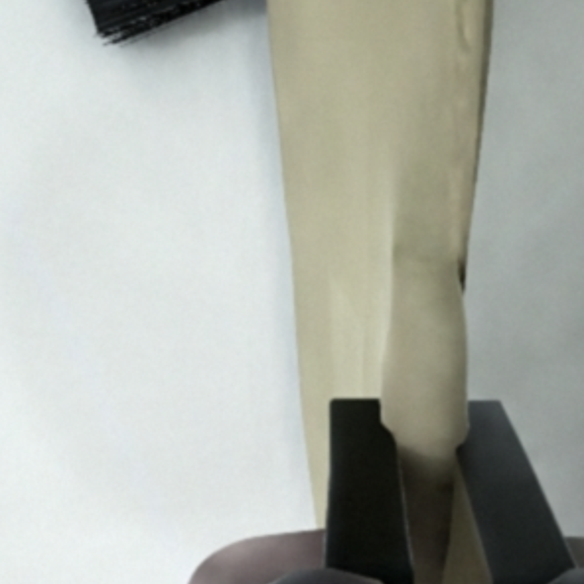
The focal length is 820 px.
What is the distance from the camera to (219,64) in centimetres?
20.6

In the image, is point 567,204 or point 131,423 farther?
point 131,423

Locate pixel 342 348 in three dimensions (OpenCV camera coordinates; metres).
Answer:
(0.010, 0.011, 0.159)

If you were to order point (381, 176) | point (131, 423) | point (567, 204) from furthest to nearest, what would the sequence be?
point (131, 423) > point (567, 204) > point (381, 176)

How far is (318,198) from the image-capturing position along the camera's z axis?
6.49 inches

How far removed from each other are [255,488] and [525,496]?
17.3 centimetres

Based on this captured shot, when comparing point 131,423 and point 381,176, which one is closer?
point 381,176

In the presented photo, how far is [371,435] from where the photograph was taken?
0.09 meters

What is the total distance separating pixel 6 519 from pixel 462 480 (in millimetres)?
201

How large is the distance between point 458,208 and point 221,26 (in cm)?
13.0

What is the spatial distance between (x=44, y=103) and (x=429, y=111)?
0.14 metres

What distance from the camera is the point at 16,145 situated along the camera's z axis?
0.21m

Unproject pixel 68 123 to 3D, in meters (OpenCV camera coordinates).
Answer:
(-0.055, -0.041, 0.211)

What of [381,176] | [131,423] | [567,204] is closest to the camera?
[381,176]

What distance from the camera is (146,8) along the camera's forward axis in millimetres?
190

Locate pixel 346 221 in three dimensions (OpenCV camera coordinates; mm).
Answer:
(10, -12, 144)

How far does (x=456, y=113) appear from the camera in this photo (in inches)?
3.59

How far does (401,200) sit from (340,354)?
0.07 meters

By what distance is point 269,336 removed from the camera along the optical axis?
22.5 cm

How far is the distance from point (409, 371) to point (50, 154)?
6.10 inches

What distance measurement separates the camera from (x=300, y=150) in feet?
0.57

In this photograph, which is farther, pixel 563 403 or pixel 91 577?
pixel 91 577

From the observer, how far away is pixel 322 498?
205 millimetres
